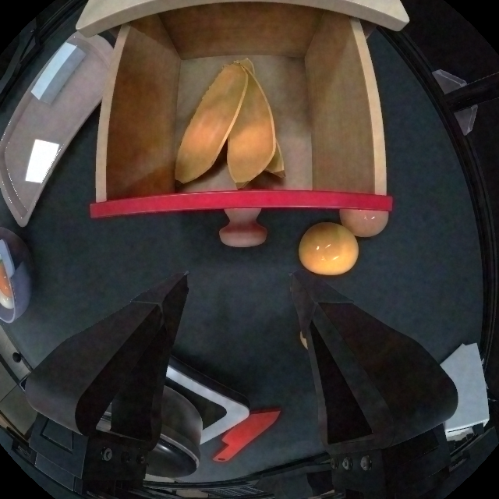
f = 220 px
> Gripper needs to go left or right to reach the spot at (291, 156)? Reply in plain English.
Compared with the jaws, the spot at (291, 156) is off to the right.
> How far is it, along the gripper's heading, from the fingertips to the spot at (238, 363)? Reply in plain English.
To be level with the spot at (238, 363), the gripper must still advance 1.4 cm.
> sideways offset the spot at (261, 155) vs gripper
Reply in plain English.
Seen from the wrist camera, the spot at (261, 155) is offset from the fingertips by 1.2 cm right.
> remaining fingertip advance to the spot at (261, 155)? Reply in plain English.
Only counting the approach direction, the spot at (261, 155) is forward of the fingertip plane by 6.2 cm.
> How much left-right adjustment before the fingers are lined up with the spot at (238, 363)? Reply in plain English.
The lateral shift required before the jaws line up with the spot at (238, 363) is 0.6 cm left.
